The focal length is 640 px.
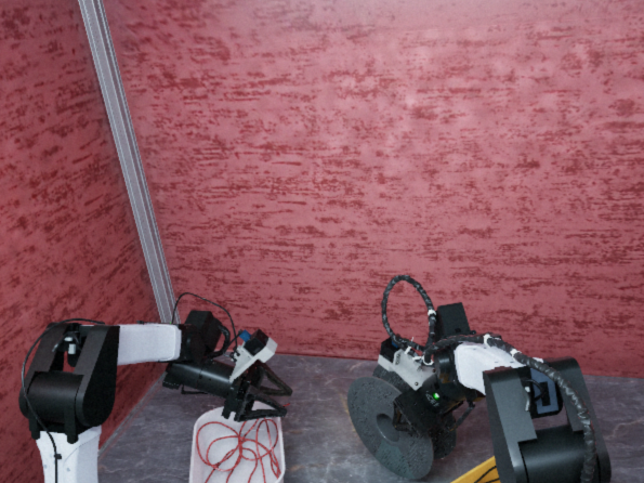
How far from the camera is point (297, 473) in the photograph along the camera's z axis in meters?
1.160

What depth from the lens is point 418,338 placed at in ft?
4.671

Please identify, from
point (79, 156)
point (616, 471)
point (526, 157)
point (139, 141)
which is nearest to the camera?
point (616, 471)

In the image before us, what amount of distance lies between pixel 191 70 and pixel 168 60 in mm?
52

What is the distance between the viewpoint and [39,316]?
1.194m

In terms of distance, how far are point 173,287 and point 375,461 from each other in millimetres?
678

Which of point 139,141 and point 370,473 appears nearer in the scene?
point 370,473

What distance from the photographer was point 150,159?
143.2 centimetres

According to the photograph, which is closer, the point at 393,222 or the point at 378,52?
the point at 378,52

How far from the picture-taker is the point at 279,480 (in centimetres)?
106.2

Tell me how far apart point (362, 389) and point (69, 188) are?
681mm

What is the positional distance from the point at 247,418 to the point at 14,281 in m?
0.471

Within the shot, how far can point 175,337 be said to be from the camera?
990mm

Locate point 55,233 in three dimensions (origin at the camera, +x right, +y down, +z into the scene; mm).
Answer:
(-499, -15, 1233)

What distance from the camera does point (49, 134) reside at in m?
1.217

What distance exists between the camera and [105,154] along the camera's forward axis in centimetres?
137.5

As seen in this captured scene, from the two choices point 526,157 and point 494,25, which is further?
point 526,157

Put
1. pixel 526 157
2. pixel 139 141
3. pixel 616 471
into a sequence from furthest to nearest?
pixel 139 141
pixel 526 157
pixel 616 471

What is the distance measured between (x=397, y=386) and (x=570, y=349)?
0.432 meters

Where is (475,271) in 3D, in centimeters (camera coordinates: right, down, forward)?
(31.7, 6.1, 130.9)

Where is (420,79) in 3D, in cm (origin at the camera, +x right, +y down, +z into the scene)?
(18.0, -29.4, 117.3)

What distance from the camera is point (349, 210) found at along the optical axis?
133.2 centimetres

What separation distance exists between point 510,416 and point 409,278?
0.381 m
